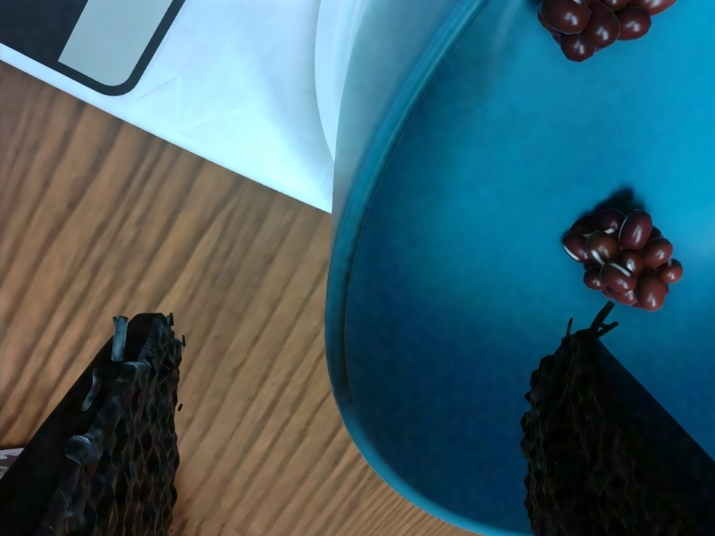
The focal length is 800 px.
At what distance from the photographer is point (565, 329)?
19.8cm

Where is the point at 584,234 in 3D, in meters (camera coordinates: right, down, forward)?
(0.055, -0.008, 0.192)

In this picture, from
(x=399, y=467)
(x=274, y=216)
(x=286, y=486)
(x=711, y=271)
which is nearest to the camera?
(x=399, y=467)

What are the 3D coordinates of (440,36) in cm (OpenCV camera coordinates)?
(0.8, -2.3, 7.8)

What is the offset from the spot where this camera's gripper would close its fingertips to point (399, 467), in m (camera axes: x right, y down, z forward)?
(0.007, 0.022, 0.030)

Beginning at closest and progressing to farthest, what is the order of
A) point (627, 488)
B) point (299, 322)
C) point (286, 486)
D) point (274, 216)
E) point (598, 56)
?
point (627, 488) → point (598, 56) → point (274, 216) → point (299, 322) → point (286, 486)

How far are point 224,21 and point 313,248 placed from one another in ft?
0.299

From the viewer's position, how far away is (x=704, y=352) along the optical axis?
0.198m

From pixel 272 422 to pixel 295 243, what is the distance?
3.47 inches

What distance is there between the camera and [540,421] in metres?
0.100

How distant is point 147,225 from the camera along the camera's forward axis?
0.725 feet

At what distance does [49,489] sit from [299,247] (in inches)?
6.72

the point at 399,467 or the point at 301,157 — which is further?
the point at 301,157

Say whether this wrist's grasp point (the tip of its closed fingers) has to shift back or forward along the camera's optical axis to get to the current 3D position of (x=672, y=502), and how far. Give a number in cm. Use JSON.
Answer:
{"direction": "back", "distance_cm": 3.9}

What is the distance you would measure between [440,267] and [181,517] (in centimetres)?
20.1

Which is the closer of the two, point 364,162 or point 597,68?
point 364,162

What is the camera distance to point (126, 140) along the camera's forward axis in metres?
0.201

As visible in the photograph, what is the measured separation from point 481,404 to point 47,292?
0.431 ft

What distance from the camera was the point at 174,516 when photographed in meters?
0.326

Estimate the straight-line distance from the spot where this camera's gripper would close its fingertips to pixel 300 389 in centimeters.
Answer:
18.3

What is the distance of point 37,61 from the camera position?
6.30 inches

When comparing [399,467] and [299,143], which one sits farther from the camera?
[299,143]

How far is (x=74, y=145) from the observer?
7.84 inches

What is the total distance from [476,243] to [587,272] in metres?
0.028

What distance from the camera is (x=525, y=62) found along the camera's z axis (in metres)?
0.158

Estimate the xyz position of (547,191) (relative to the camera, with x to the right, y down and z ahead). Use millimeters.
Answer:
(43, -18, 184)

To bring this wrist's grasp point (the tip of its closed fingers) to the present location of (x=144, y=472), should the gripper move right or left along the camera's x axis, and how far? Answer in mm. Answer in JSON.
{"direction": "left", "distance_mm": 23}
